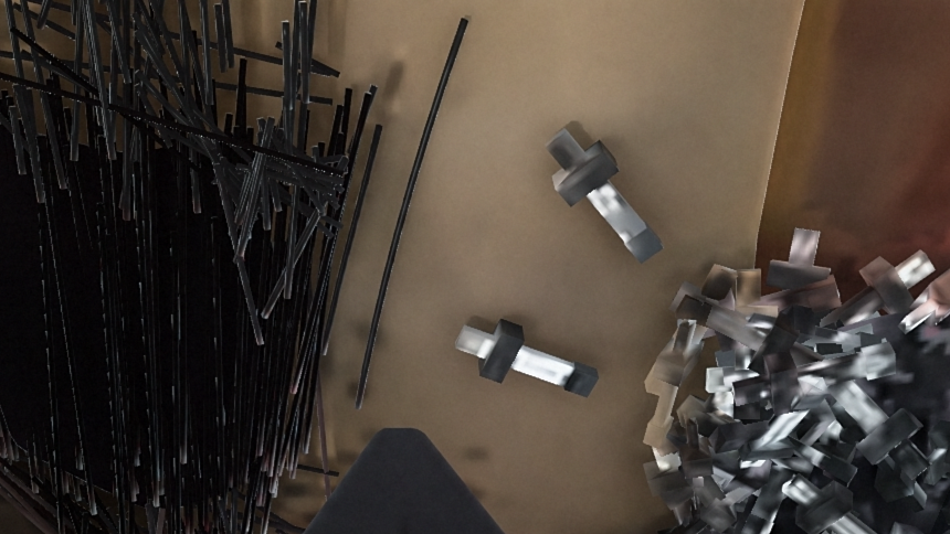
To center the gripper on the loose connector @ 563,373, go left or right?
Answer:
right
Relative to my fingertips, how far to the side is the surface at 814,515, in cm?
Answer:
5.6 to the right
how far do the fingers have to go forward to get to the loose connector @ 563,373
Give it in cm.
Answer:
4.3
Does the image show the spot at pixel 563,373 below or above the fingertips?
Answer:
above
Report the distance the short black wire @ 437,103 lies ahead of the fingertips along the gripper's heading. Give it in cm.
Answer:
4.4
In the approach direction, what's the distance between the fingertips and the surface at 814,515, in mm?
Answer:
33
